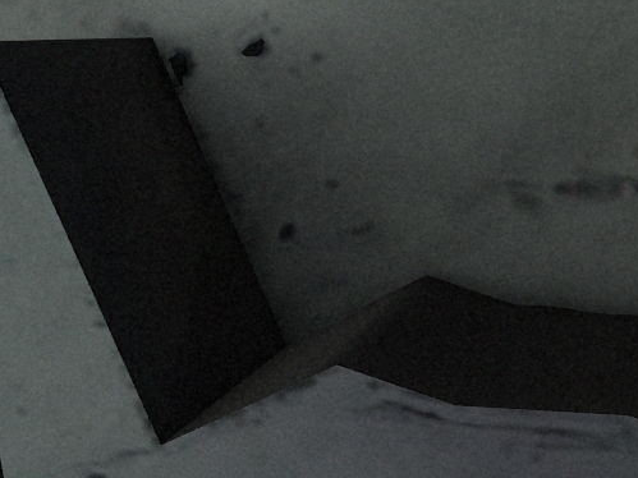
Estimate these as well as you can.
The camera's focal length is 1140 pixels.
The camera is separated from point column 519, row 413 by 38.3 cm.
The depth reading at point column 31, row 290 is 43.1 cm.
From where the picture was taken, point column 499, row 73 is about 50.8 cm away.
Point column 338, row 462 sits 40.6 cm from the camera.
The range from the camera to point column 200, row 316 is 49.1 cm.
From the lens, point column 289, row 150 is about 54.2 cm away.
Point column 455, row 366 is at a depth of 42.6 cm.
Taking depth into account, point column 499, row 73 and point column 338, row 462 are 19.8 cm apart.
